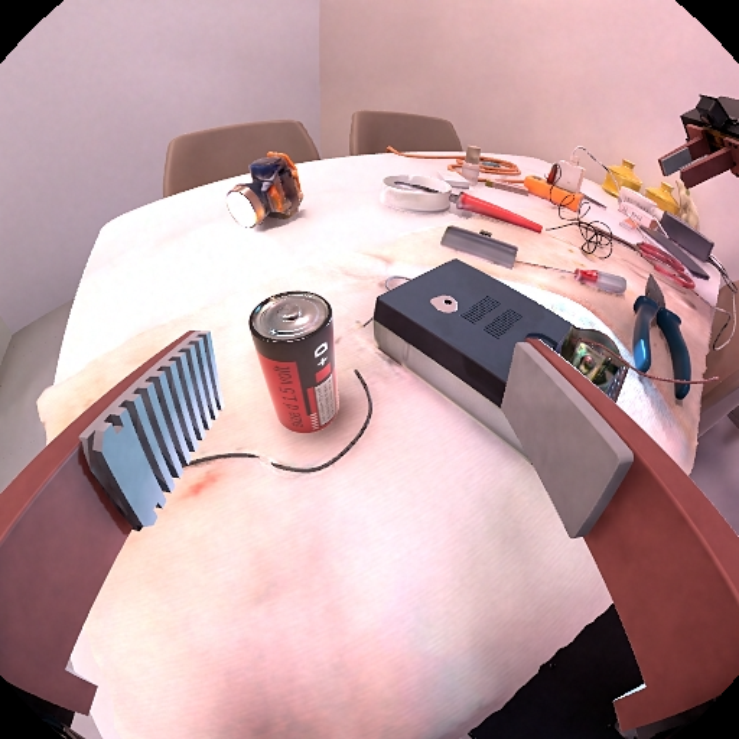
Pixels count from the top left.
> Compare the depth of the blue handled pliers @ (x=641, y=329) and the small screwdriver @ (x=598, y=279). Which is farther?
The small screwdriver is the more distant one.
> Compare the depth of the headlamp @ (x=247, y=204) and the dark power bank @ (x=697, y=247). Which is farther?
The dark power bank is the more distant one.
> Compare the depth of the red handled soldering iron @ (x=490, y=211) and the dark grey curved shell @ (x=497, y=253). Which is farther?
The red handled soldering iron is the more distant one.
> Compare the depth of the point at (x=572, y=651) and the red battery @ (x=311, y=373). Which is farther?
The point at (x=572, y=651) is the more distant one.
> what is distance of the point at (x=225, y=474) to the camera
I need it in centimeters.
13.3 centimeters or so.
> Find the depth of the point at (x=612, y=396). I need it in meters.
Close to 0.127 meters.
